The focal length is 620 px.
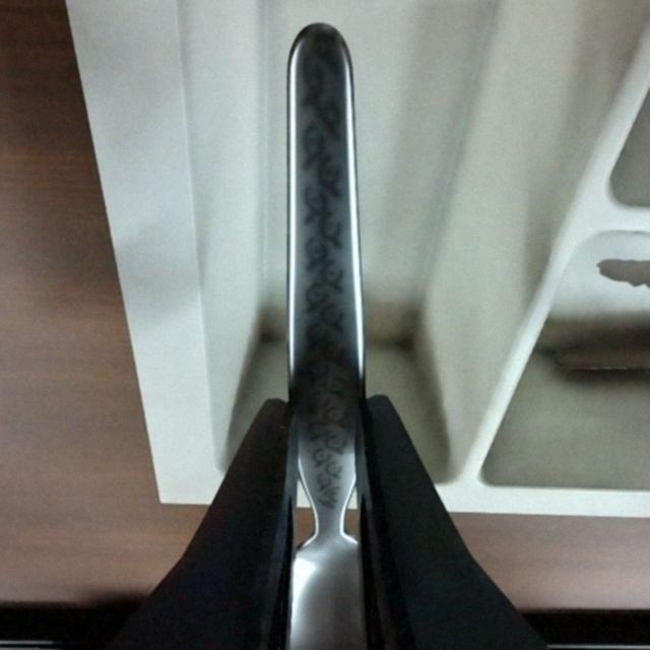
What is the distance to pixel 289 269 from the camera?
2.91 inches

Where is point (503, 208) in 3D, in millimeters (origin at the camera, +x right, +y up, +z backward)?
(42, 27, -145)

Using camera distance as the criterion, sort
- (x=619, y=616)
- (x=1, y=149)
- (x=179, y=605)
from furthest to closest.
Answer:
(x=619, y=616) > (x=1, y=149) > (x=179, y=605)

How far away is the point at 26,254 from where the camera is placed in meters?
0.19

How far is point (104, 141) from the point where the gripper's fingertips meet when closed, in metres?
0.06

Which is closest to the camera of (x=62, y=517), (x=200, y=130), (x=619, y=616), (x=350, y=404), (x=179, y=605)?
(x=179, y=605)

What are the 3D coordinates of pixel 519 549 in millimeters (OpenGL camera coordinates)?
(105, -122, -335)

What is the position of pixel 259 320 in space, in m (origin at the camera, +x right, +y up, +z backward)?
(-0.022, 0.002, -0.204)

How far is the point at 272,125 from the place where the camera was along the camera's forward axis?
15.8 centimetres

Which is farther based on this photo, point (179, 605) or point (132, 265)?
point (132, 265)

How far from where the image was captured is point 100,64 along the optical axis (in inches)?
3.95

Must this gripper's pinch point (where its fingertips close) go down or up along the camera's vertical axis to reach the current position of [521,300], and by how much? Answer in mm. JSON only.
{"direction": "up", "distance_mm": 21}

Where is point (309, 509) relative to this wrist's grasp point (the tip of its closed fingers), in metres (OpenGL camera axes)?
(-0.008, -0.075, -0.206)

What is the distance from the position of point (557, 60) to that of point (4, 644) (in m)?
0.43

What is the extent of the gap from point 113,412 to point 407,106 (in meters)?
0.17

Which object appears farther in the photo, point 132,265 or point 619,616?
point 619,616

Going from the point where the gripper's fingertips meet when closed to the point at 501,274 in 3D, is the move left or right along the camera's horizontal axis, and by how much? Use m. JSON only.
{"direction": "right", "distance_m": 0.042}

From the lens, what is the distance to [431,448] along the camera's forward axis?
0.19m

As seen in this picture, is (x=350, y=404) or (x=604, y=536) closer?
(x=350, y=404)

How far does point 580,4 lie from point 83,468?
254 millimetres

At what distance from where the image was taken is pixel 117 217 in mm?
121

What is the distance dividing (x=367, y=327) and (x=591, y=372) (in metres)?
0.08

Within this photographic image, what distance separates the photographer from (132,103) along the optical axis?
0.10 metres

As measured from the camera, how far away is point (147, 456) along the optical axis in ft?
0.88

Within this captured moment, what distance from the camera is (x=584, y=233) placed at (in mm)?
125

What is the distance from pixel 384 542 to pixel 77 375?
195mm

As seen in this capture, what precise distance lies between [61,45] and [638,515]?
0.22 meters
